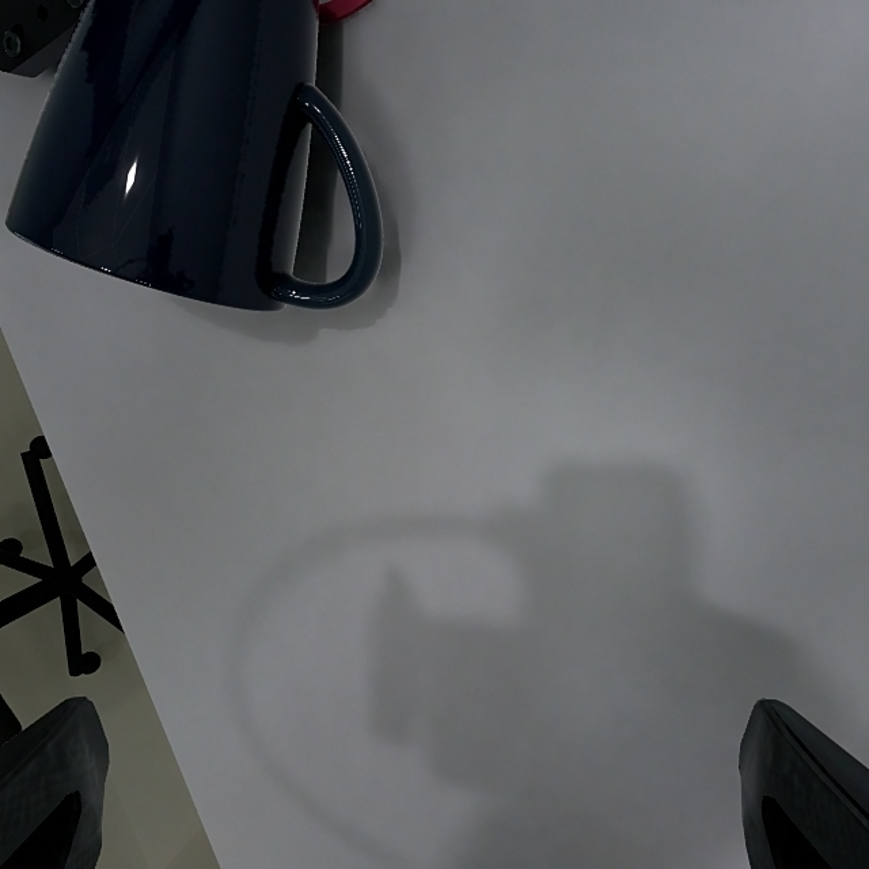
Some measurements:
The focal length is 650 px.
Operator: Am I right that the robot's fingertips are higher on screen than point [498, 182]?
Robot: No.
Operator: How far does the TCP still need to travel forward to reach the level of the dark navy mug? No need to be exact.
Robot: 13 centimetres in the pointing direction.
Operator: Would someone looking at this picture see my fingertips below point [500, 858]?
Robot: No.
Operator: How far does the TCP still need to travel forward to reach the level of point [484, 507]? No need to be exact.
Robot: 14 centimetres in the pointing direction.
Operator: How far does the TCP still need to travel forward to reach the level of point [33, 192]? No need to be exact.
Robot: 13 centimetres in the pointing direction.
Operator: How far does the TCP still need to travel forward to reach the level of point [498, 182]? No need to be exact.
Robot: 16 centimetres in the pointing direction.
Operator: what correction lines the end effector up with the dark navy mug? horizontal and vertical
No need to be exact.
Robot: The offset is 6 centimetres left and 6 centimetres up.
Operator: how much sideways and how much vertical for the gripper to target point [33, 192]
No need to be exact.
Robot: That's 11 centimetres left and 6 centimetres up.
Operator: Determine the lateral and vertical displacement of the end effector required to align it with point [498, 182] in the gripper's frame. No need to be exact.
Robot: The offset is 2 centimetres right and 6 centimetres up.
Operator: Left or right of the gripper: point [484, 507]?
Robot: Should be right.
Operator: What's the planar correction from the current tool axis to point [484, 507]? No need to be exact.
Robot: To center point [484, 507] on the tool axis, the gripper moves 2 centimetres right and 6 centimetres down.
